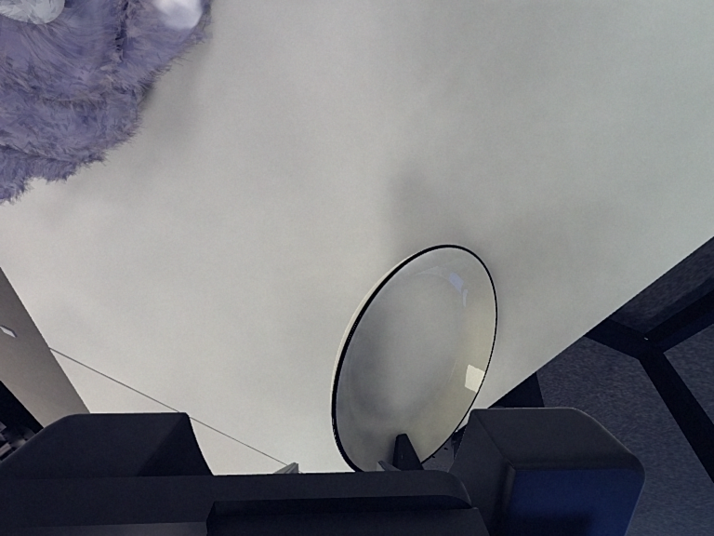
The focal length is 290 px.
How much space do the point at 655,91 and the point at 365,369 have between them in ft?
0.79

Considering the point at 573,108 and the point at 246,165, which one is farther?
the point at 246,165

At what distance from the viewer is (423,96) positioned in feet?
0.64

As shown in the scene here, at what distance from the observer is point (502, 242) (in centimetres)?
23.4

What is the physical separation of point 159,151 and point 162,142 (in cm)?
1.1

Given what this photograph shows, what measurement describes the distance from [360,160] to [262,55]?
100 millimetres

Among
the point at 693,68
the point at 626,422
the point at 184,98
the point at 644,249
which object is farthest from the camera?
the point at 626,422

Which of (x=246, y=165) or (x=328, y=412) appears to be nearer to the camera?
(x=246, y=165)

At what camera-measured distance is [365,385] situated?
215mm

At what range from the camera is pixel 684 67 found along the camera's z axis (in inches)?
6.08

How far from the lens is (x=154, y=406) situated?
68.7 cm

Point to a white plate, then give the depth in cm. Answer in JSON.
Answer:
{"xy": [443, 311], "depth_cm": 25.8}

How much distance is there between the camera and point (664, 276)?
91.0cm

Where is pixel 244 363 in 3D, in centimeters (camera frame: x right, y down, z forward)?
(-17.8, 15.0, 45.8)

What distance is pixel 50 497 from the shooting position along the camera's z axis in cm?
3.1

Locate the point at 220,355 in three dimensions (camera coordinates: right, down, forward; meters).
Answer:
(-0.219, 0.141, 0.466)

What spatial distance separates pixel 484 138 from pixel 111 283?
0.53 m

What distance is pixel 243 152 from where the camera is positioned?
0.842 feet
